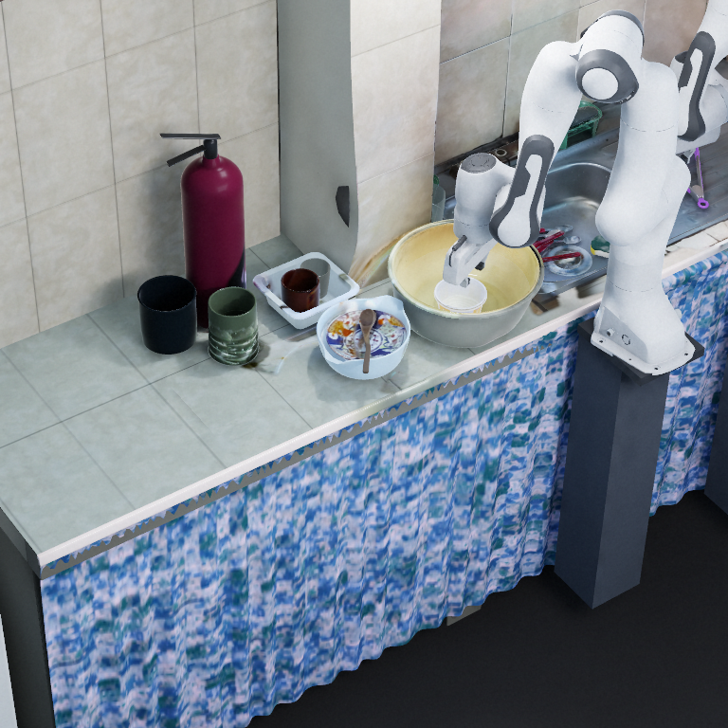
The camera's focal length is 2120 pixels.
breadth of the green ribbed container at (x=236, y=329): 0.1 m
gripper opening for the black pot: 0.1 m
